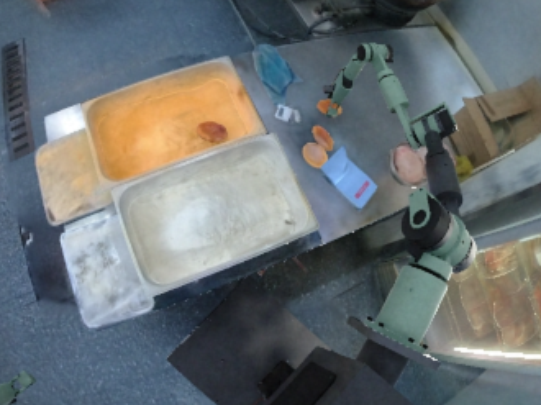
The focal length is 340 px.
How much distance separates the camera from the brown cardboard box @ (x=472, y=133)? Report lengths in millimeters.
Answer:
Estimated at 1222 mm.
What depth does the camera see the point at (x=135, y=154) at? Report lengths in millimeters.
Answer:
It's roughly 1071 mm from the lens.
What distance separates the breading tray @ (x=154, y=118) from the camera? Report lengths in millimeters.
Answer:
Maybe 1099 mm.
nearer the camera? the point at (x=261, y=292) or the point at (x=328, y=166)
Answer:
Should be the point at (x=328, y=166).
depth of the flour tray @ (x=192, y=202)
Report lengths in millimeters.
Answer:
About 1044 mm.
